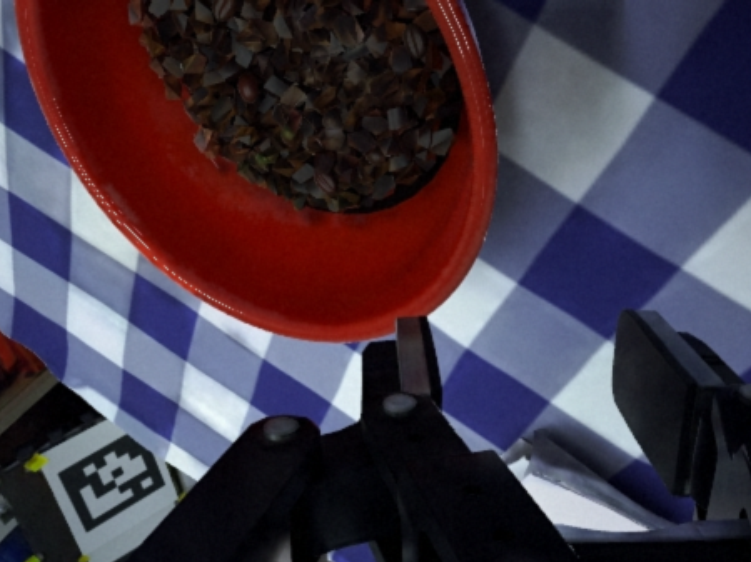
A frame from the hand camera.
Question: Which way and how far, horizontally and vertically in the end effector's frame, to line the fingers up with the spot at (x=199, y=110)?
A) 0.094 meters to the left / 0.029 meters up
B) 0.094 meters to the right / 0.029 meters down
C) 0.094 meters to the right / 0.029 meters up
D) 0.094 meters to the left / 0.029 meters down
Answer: A

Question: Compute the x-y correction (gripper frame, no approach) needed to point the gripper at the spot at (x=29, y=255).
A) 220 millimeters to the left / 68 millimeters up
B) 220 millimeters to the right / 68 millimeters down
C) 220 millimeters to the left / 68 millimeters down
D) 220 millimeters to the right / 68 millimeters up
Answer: C

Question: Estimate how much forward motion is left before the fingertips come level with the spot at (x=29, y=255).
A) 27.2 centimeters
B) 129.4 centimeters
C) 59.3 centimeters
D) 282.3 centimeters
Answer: A

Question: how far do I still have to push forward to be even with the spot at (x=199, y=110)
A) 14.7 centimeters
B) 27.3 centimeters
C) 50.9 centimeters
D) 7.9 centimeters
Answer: A

